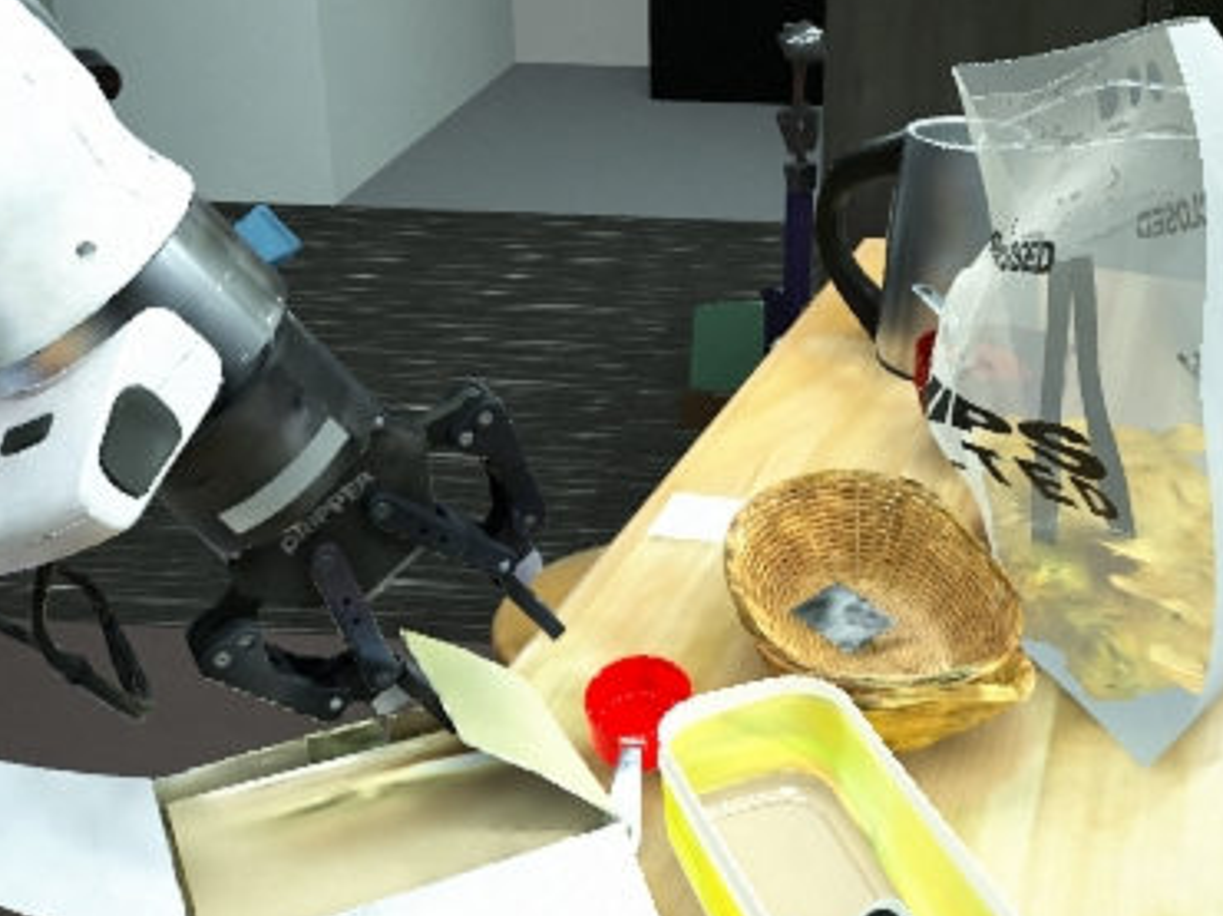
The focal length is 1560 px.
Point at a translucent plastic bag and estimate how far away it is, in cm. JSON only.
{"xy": [1112, 269], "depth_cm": 84.9}
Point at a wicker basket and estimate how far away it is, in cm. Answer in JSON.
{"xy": [943, 600], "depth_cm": 98.2}
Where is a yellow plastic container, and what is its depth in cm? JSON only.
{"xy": [804, 758], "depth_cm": 85.7}
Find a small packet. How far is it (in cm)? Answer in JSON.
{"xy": [847, 626], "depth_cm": 96.4}
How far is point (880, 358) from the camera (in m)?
1.460
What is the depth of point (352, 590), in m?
0.555
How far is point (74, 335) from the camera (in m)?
0.460
